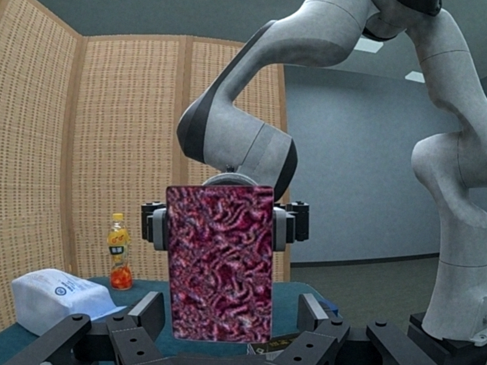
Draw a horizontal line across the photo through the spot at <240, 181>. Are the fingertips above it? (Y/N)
N.
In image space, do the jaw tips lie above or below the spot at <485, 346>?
The jaw tips appear above the spot at <485, 346> in the picture.
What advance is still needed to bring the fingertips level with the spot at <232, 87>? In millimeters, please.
Something like 222 millimeters.
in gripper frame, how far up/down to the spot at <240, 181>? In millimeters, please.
Move the gripper 79 millimeters up.
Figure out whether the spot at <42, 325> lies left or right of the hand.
Left for the spot at <42, 325>.
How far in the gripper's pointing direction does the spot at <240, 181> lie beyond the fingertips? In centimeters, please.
About 11.0 centimeters, forward only.
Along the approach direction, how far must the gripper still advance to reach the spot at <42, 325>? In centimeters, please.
That'd be 20.8 centimeters.
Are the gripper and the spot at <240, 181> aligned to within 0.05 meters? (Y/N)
N
